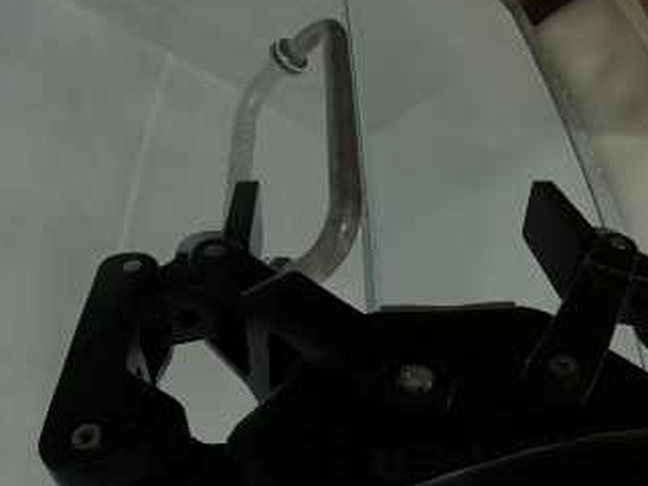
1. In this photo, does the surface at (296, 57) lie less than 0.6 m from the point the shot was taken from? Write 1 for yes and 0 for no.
1
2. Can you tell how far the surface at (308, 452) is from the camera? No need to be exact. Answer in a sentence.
The estimated depth of the surface at (308, 452) from the camera is 0.07 m.
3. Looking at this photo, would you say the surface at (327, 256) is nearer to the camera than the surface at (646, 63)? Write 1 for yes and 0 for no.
1
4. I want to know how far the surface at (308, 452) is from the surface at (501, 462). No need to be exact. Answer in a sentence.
The distance of the surface at (308, 452) from the surface at (501, 462) is about 0.03 m.
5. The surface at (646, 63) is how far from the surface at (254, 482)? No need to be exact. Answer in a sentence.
distance from the surface at (254, 482) to the surface at (646, 63) is roughly 1.27 m
